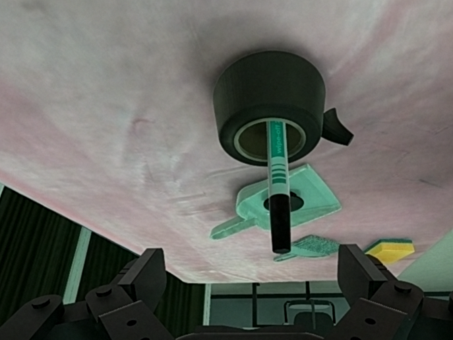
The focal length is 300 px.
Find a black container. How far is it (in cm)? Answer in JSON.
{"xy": [242, 135], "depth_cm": 30.2}
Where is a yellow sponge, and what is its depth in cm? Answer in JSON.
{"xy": [383, 253], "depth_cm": 63.6}
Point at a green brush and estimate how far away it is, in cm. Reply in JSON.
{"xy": [304, 245], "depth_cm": 65.6}
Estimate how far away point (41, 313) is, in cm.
9.4
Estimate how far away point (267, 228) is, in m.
0.513
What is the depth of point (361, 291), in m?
0.114
